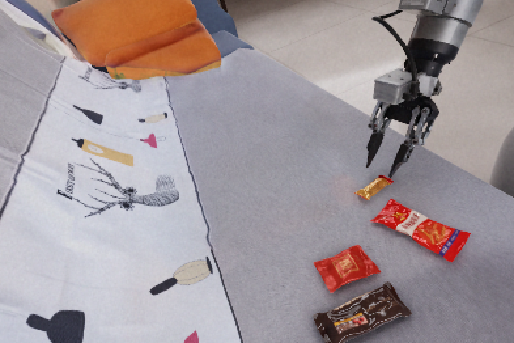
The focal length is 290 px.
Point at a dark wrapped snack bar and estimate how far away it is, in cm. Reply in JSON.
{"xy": [387, 309], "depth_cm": 36.8}
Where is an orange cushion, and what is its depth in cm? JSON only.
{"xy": [109, 32], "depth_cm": 105.1}
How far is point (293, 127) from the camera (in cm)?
73.3
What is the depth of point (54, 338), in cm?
34.1
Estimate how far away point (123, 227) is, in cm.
54.3
